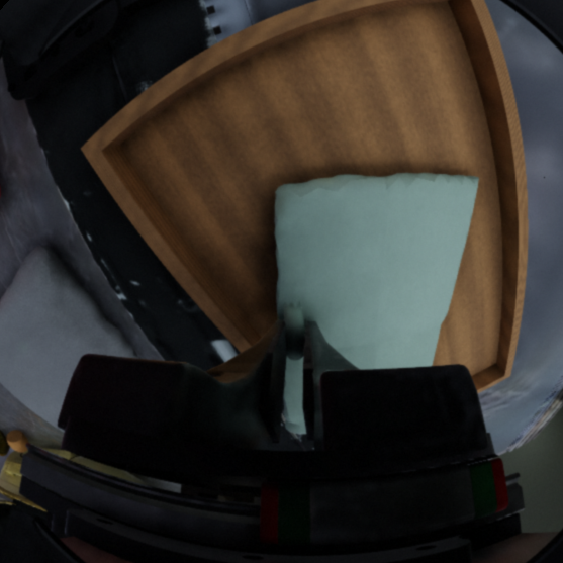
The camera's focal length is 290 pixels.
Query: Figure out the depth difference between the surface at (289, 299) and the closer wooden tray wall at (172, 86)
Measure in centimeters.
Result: 5.6 cm
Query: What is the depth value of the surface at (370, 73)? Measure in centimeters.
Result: 9.6 cm
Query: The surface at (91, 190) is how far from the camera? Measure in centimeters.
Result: 12.9 cm
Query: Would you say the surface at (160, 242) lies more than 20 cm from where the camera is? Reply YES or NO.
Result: NO
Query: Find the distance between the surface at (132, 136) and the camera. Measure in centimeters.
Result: 10.8 cm
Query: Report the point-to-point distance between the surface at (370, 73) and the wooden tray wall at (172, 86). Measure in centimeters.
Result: 7.9 cm
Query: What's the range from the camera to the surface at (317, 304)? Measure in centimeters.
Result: 14.2 cm
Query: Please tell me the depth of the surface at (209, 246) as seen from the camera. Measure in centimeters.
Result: 14.0 cm
